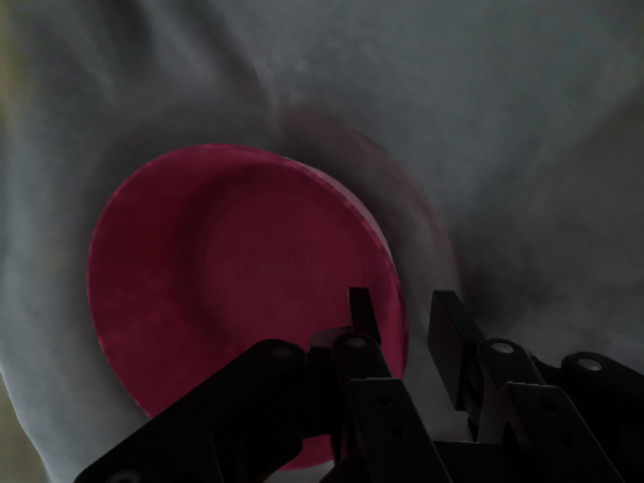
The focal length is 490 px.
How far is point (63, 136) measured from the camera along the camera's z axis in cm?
19.5

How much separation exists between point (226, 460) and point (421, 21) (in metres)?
0.115

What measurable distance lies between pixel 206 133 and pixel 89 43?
56mm

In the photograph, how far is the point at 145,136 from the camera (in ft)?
0.666

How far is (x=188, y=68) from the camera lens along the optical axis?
0.187 metres

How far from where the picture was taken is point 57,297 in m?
0.207

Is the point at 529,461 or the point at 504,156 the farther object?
the point at 504,156

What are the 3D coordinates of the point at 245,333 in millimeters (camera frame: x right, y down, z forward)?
(-35, 42, 222)

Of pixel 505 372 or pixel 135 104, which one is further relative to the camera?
pixel 135 104

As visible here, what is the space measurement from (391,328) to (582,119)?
0.095 meters

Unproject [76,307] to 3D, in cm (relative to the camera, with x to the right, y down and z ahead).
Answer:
(-10.7, 2.9, 21.0)

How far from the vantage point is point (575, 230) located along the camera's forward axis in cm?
13.8

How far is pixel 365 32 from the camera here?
0.450 feet

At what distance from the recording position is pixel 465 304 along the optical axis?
167 mm

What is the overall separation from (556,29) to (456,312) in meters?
0.080

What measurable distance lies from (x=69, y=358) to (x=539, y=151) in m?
0.200

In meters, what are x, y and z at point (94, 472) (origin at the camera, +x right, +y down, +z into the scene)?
(-0.037, 0.037, 0.078)

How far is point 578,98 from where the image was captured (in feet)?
0.369

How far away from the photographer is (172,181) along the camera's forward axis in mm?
180

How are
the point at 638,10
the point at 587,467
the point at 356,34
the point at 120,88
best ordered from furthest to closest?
the point at 120,88 → the point at 356,34 → the point at 638,10 → the point at 587,467

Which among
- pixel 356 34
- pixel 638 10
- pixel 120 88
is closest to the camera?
pixel 638 10

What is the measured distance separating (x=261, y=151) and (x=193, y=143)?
0.081 m

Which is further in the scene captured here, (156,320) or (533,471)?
(156,320)
